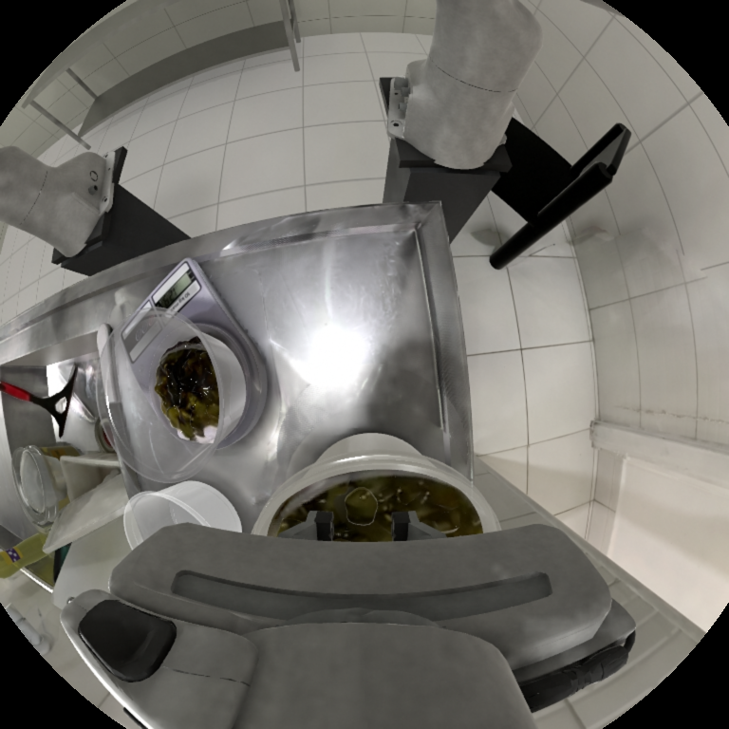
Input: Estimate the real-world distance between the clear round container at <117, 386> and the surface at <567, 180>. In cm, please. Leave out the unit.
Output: 148.3
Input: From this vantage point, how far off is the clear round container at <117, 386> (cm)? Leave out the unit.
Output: 23.6
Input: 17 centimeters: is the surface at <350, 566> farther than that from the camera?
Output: no
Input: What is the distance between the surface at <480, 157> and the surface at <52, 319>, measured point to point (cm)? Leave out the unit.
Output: 77.9
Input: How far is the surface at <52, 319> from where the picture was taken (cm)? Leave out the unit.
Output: 34.4
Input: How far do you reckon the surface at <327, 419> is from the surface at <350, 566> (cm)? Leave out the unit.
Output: 25.2
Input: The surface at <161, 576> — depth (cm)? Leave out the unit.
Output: 7.5
